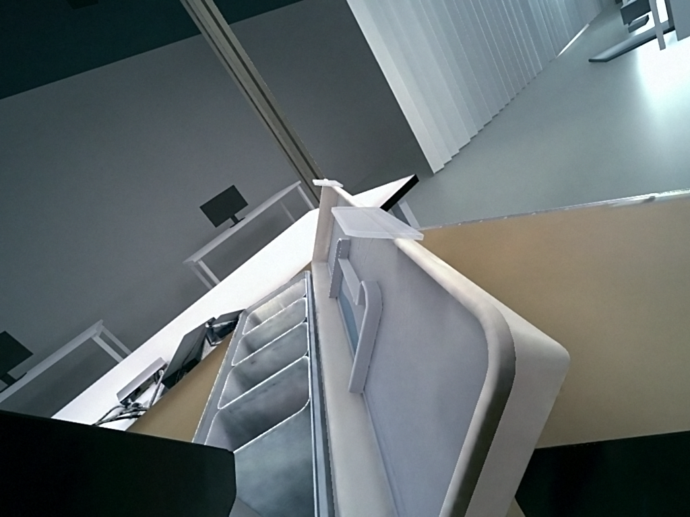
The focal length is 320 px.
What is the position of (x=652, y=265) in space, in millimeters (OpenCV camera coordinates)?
(251, 6, 259)

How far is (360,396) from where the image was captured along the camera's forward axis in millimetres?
179

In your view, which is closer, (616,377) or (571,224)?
(616,377)

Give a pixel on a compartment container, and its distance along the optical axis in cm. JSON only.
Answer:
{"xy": [284, 355], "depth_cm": 30.6}

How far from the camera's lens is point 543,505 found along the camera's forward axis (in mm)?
62

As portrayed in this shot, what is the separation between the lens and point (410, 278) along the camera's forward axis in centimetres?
13.3

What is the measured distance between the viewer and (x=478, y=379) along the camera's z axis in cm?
8.1

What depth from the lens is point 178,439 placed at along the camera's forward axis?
450 mm

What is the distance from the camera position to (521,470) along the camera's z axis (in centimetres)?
6.1

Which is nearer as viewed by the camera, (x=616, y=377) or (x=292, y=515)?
(x=616, y=377)

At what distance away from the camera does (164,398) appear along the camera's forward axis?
58.8cm

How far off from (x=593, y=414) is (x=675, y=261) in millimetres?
152

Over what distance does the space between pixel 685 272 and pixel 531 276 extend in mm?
109

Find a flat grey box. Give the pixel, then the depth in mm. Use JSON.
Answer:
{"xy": [137, 389], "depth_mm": 746}

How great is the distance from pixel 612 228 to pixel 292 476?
36.7 cm

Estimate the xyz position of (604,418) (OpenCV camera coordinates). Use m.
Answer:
(0.157, 0.097, 0.192)

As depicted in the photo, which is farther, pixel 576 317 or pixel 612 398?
pixel 576 317

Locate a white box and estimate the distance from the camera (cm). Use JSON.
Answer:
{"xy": [396, 385], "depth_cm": 13.3}

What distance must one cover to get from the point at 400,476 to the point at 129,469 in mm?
109

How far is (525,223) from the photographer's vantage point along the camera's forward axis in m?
0.412
